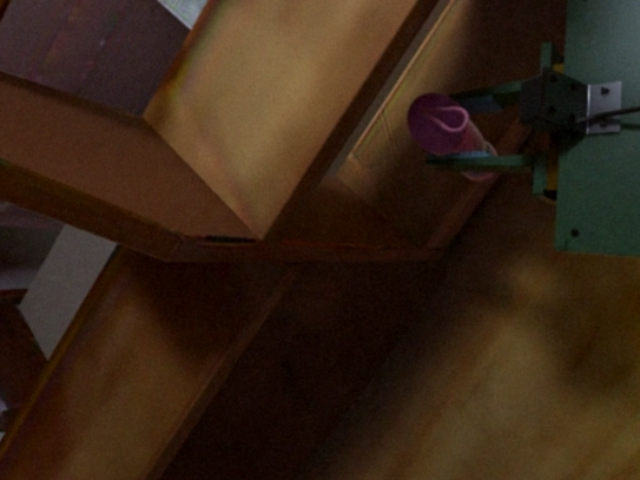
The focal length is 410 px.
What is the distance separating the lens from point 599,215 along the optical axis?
179 mm

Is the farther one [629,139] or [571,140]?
[571,140]

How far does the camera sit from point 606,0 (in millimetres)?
178

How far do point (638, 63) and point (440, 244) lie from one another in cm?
27.3

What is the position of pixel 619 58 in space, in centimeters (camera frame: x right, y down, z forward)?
(16.5, -9.5, 17.3)

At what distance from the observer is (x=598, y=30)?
181mm

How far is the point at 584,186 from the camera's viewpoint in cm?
18.5

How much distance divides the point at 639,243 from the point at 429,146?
131 mm

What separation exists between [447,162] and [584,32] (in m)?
0.11

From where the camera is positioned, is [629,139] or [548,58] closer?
[629,139]

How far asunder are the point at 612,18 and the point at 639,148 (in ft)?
0.24

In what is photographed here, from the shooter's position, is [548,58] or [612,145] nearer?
[612,145]

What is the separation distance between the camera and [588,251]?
0.599ft

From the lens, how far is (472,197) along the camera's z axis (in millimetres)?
395

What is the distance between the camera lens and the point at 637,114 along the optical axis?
0.17 m

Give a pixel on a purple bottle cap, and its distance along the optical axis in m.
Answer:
(433,112), 0.229 m

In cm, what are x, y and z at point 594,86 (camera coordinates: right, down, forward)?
(15.4, -8.1, 18.0)

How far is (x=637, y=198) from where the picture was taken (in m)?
0.17
